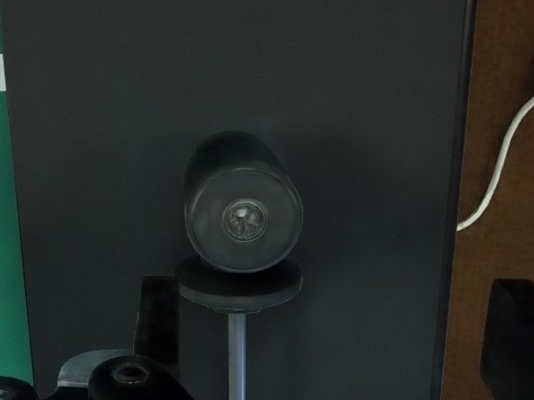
**How far are you from the dark cylinder located at x=238, y=218? Measure from the fingertips. Reply in plain English.**
approx 0.032 metres

**Robot, how far forward along the gripper's axis is the surface at x=67, y=120 from your fingertips? Reply in plain English.**
0.058 metres ahead.

**Give the up/down error between the gripper's forward axis and the surface at x=67, y=120, measured in the wrist camera view. Reply in plain English.**
Just 0.025 metres up.

**What is the lateral distance, with direction, from the gripper tips to the surface at x=67, y=120? Reply in plain English.**
Best guess: 0.057 metres to the left.

**What's the distance from the claw tips to the surface at x=0, y=290? Reply in plain English.**
Around 0.212 metres to the surface at x=0, y=290.

